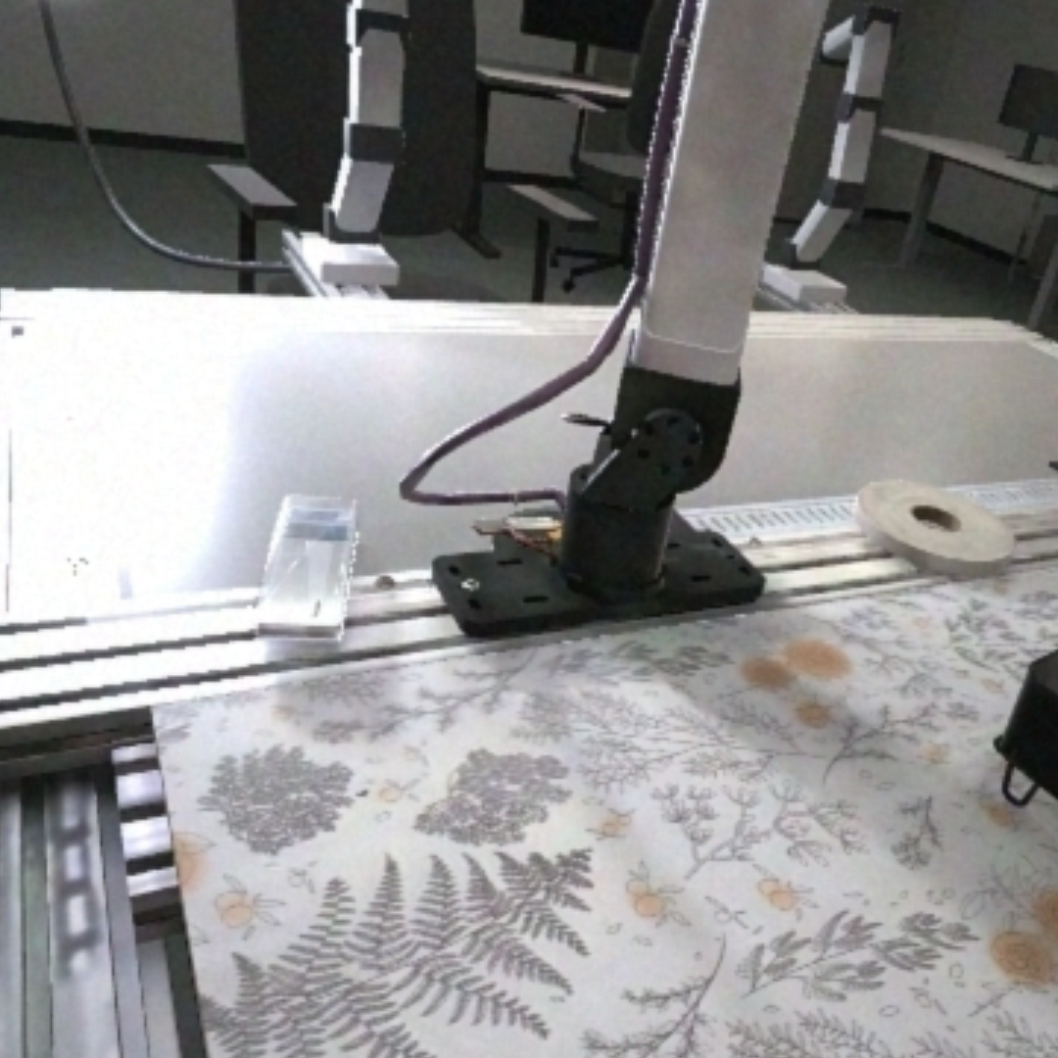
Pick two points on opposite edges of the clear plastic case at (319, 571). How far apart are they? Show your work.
True span: about 4.6 cm
Edge pixels: (264, 563), (352, 576)
Span in pixels = sqrt((352 - 264)^2 + (576 - 563)^2) = 89 px
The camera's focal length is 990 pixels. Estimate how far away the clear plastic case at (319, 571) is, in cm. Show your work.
Distance = focal length * true span / span in pixels = 990 * 4.6 / 89 = 51.2 cm
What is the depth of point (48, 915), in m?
0.406
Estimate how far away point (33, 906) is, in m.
0.418
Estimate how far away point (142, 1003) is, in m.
0.382
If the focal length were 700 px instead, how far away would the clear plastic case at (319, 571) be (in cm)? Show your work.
Distance = focal length * true span / span in pixels = 700 * 4.6 / 89 = 36.2 cm
